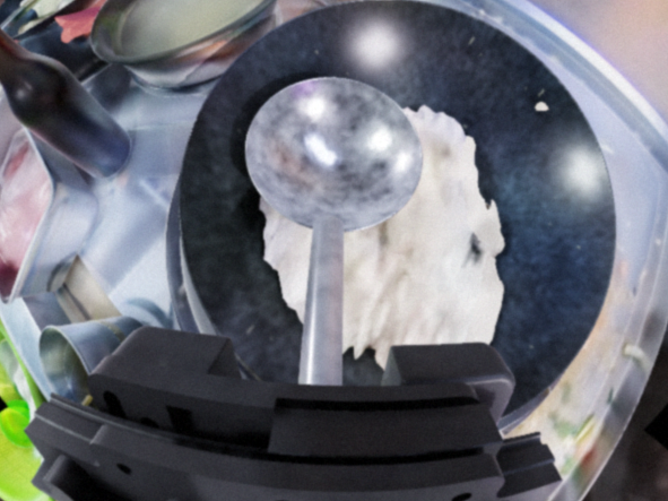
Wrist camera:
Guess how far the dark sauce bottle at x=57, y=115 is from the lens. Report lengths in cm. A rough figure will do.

21 cm

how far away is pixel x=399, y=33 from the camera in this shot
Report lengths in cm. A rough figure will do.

26 cm

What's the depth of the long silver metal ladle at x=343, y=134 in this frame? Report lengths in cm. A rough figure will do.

25 cm

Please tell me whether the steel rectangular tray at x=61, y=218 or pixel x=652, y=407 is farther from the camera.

pixel x=652, y=407

